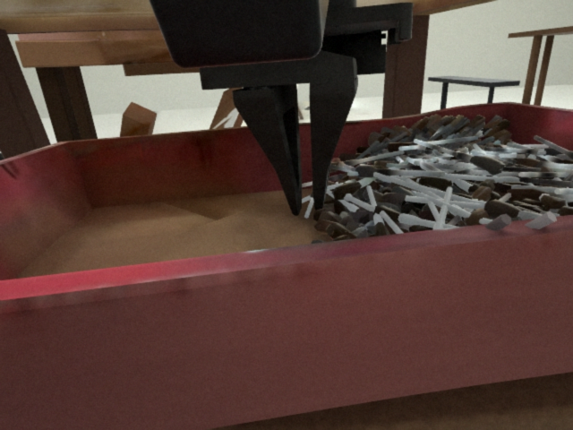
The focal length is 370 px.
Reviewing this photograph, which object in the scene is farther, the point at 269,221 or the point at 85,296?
the point at 269,221

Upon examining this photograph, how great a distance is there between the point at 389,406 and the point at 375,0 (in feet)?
2.055

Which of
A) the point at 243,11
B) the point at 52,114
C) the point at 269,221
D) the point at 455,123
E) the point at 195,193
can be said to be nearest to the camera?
the point at 243,11

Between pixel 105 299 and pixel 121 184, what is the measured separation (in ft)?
0.682

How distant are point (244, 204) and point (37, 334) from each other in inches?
6.95

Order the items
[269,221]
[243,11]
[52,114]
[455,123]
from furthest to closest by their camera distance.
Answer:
[52,114]
[455,123]
[269,221]
[243,11]

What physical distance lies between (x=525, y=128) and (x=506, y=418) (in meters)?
0.220

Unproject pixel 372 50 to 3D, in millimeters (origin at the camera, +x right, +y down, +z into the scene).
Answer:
(45, -86, 194)

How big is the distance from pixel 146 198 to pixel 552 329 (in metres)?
0.234

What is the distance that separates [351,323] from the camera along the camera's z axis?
0.262ft

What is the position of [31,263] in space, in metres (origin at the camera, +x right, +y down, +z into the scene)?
(-0.119, 0.023, 0.173)

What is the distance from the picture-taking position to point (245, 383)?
0.085m

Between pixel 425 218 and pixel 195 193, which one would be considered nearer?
pixel 425 218

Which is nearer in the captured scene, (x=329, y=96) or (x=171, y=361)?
(x=171, y=361)

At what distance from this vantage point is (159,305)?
0.070m

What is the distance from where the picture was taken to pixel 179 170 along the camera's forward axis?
26.2cm

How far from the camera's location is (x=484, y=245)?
0.076 meters

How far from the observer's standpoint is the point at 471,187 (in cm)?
18.5

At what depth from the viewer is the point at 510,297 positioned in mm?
83

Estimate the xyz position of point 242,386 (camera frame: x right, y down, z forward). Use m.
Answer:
(-0.010, 0.040, 0.086)

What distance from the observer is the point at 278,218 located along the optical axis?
0.707ft

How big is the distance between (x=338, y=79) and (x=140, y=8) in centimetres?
50.7

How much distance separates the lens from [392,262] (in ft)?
0.241
